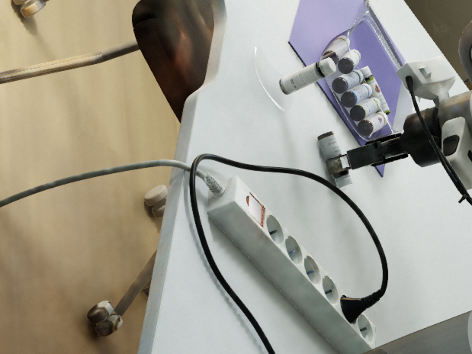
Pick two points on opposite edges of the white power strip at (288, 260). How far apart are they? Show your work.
Real size ≈ 5.9 cm
Edges: (269, 279), (303, 248)
Size in the image = √((303 - 269)² + (279 - 248)²) = 46 px
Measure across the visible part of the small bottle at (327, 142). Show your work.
Real size ≈ 3.5 cm
Edges: (324, 133), (333, 157)
Size in the image = √((333 - 324)² + (157 - 133)²) = 26 px
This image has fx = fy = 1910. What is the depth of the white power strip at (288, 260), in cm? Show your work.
Distance = focal length × real size / size in the image = 1910 × 5.9 / 46 = 245.0 cm
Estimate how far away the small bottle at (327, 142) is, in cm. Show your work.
Distance = focal length × real size / size in the image = 1910 × 3.5 / 26 = 257.1 cm
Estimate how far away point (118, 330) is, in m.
3.467
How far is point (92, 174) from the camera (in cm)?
230.2
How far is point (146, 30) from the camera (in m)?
3.005
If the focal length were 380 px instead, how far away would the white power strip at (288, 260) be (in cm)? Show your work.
Distance = focal length × real size / size in the image = 380 × 5.9 / 46 = 48.7 cm
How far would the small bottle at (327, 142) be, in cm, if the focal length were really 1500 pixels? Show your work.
Distance = focal length × real size / size in the image = 1500 × 3.5 / 26 = 201.9 cm
